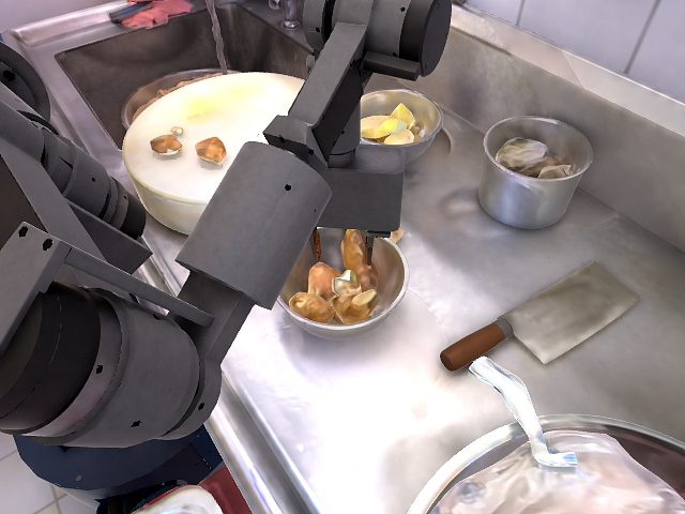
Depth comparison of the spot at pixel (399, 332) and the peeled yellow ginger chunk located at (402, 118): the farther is the peeled yellow ginger chunk located at (402, 118).
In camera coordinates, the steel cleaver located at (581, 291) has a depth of 663 mm.
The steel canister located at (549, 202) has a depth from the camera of 704 mm.
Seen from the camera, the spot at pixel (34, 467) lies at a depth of 1078 mm.
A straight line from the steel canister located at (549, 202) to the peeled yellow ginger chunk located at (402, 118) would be 295 mm long.
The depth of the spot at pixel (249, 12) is 1316 mm.
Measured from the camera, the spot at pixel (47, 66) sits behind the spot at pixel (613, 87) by 453 mm.
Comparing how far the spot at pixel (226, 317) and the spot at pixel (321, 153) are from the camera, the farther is the spot at pixel (321, 153).
